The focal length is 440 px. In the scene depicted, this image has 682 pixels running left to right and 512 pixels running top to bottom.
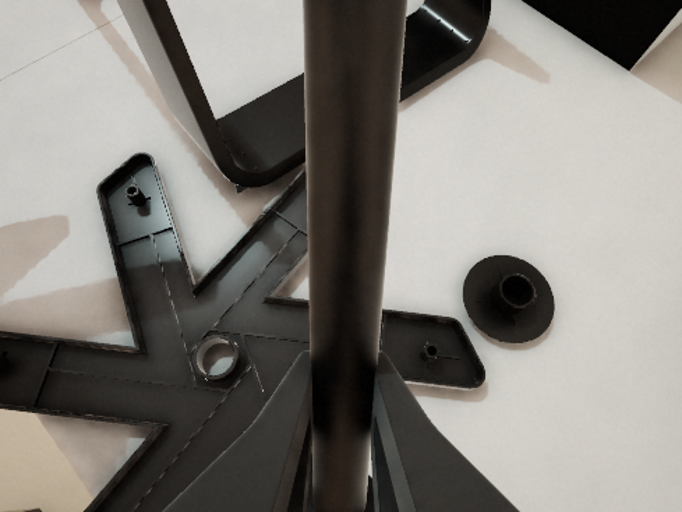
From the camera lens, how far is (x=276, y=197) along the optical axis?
0.267m

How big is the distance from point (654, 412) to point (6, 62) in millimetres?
448

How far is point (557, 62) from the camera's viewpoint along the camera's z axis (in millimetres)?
317

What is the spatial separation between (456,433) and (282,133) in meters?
0.194

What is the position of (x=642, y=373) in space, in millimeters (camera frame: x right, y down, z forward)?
(160, 62, 232)

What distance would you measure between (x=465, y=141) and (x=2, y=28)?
1.087 feet

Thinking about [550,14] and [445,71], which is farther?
[550,14]

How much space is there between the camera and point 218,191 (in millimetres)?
267

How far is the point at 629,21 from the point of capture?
0.965 feet

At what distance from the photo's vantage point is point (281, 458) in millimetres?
66

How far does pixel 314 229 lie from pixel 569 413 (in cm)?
20.6

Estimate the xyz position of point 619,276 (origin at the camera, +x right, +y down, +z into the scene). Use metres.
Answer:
(0.162, 0.012, 0.253)

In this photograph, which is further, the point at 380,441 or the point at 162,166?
the point at 162,166

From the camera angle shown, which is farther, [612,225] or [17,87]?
[17,87]

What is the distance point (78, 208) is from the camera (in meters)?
0.260

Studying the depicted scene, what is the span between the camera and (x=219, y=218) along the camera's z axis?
260 millimetres

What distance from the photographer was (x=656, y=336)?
240 mm

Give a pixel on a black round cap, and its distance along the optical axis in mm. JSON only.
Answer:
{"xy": [499, 303], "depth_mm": 232}
